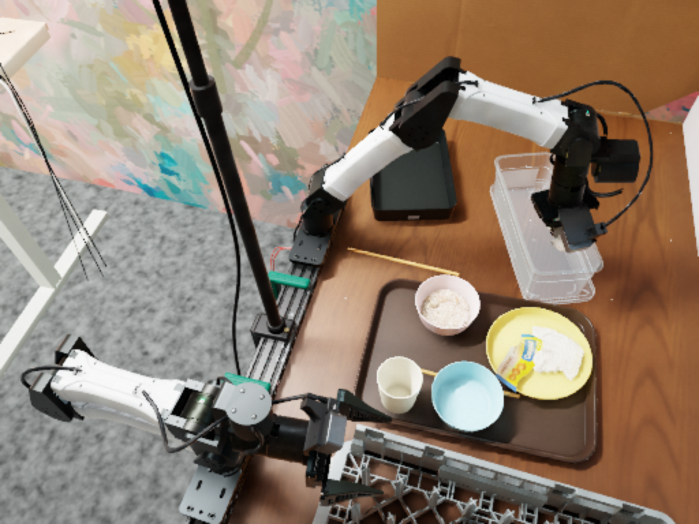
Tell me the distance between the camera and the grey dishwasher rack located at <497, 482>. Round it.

Around 0.87 m

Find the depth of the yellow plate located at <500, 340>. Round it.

Around 1.07 m

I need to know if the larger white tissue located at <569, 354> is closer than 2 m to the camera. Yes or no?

Yes

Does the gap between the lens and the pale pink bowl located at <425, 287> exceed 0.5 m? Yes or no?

Yes

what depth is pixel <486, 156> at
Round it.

Around 1.38 m

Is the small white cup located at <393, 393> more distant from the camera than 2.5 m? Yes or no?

No

